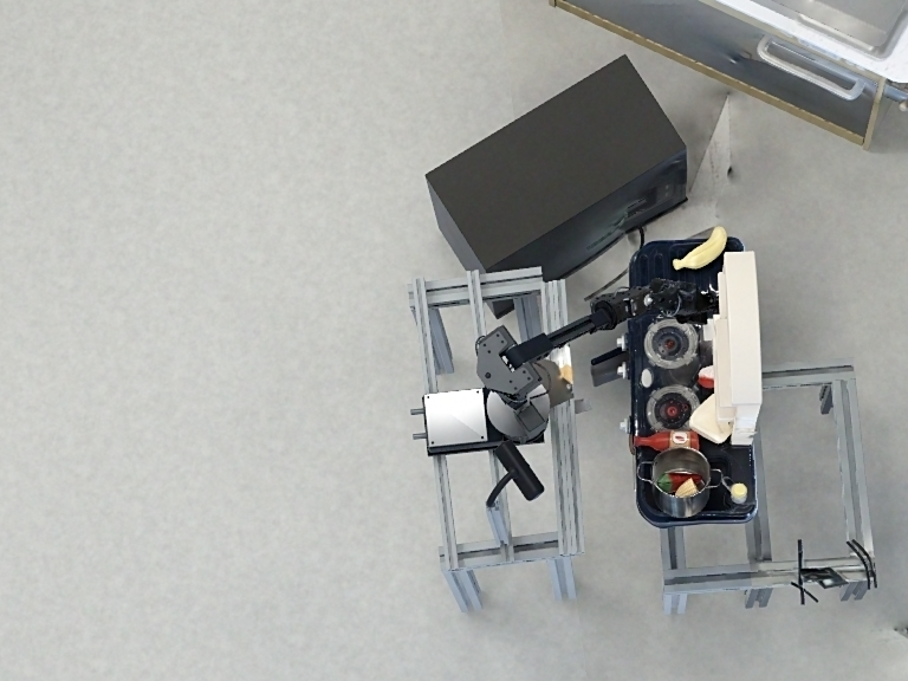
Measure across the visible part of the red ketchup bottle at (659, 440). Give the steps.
Actual size ≈ 10.2 cm
Edge pixels: (633, 442), (698, 439)
Apparent size = √((698 − 633)² + (442 − 439)²) = 65 px
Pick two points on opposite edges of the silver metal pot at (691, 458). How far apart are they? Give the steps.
Actual size ≈ 11.0 cm
Edge pixels: (656, 455), (705, 505)
Apparent size = √((705 − 656)² + (505 − 455)²) = 70 px
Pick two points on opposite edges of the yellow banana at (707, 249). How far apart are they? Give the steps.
Actual size ≈ 8.6 cm
Edge pixels: (685, 267), (726, 234)
Apparent size = √((726 − 685)² + (267 − 234)²) = 53 px
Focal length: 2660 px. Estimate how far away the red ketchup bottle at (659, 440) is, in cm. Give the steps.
Depth = focal length × actual size / apparent size = 2660 × 10.2 / 65 = 417.4 cm
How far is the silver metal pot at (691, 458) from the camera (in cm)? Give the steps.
Depth = focal length × actual size / apparent size = 2660 × 11.0 / 70 = 418.0 cm
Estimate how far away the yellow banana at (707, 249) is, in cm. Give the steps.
Depth = focal length × actual size / apparent size = 2660 × 8.6 / 53 = 431.6 cm
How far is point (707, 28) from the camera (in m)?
4.681
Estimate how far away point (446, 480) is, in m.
4.218
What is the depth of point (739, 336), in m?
3.885
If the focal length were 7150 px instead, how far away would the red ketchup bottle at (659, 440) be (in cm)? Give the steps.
Depth = focal length × actual size / apparent size = 7150 × 10.2 / 65 = 1122.0 cm
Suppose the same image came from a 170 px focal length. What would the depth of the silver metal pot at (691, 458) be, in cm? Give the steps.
Depth = focal length × actual size / apparent size = 170 × 11.0 / 70 = 26.7 cm
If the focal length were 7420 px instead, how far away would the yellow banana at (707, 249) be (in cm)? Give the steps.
Depth = focal length × actual size / apparent size = 7420 × 8.6 / 53 = 1204.0 cm
